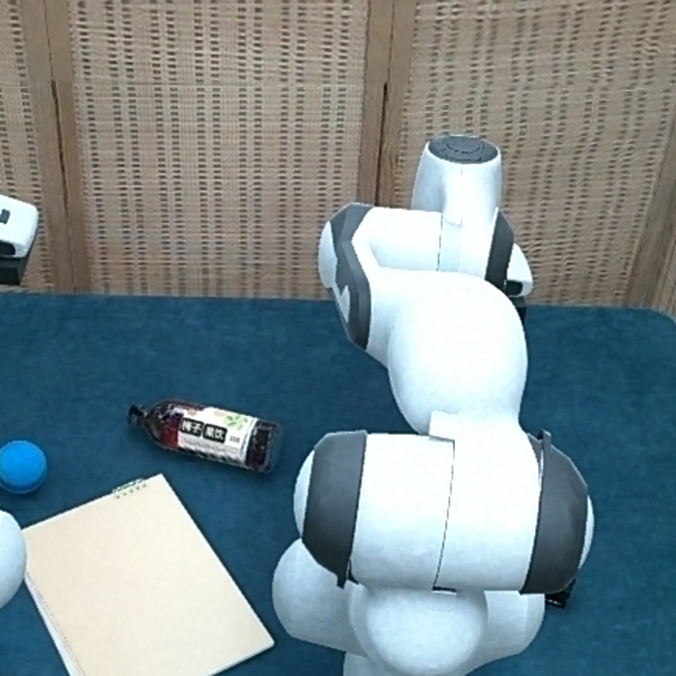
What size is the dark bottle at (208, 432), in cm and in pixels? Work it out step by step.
True size ≈ 19.1 cm
Endpoints: (139, 416), (279, 449)
Size in the image = sqrt((279 - 139)^2 + (449 - 416)^2) = 144 px
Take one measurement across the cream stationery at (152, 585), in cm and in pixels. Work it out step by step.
True size ≈ 22.4 cm
Endpoints: (51, 635), (216, 555)
Size in the image = sqrt((216 - 51)^2 + (635 - 555)^2) = 183 px
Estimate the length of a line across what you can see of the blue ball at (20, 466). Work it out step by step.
True size ≈ 6.6 cm
Endpoints: (20, 441), (20, 493)
Size in the image = 493 - 441 = 52 px
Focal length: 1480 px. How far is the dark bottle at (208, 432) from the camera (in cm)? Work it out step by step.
Depth = focal length * true size / size in the image = 1480 * 19.1 / 144 = 196.3 cm
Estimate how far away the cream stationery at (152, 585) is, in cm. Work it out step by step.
Depth = focal length * true size / size in the image = 1480 * 22.4 / 183 = 181.2 cm
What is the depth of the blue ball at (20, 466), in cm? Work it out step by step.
Depth = focal length * true size / size in the image = 1480 * 6.6 / 52 = 187.8 cm
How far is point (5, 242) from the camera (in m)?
1.531
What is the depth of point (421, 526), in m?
1.049
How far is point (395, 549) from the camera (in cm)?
105.8
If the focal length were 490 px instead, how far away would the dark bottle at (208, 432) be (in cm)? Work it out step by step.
Depth = focal length * true size / size in the image = 490 * 19.1 / 144 = 65.0 cm
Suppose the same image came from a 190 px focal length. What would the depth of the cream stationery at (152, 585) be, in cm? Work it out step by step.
Depth = focal length * true size / size in the image = 190 * 22.4 / 183 = 23.3 cm
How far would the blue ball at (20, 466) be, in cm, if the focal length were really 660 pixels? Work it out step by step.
Depth = focal length * true size / size in the image = 660 * 6.6 / 52 = 83.8 cm
